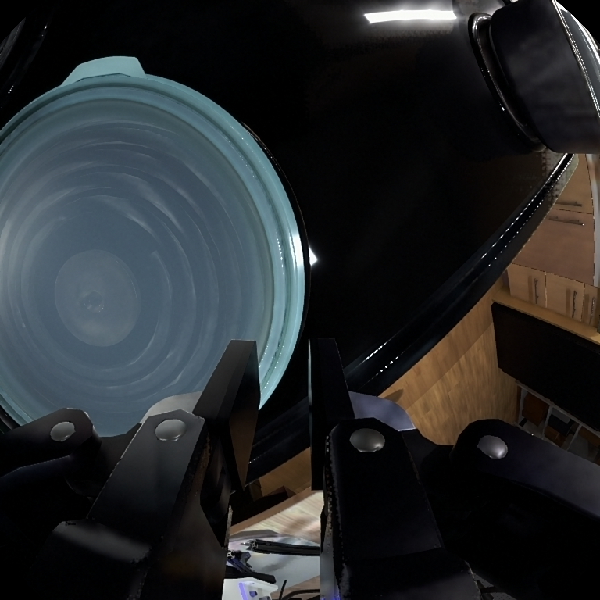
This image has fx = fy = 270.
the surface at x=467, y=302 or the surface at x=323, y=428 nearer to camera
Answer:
the surface at x=323, y=428
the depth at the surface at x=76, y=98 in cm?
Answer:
6.9 centimeters
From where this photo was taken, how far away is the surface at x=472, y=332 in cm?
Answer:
163.3 centimeters
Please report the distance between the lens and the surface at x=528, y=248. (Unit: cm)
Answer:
116.5 centimeters
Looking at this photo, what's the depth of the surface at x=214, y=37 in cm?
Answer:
9.7 centimeters
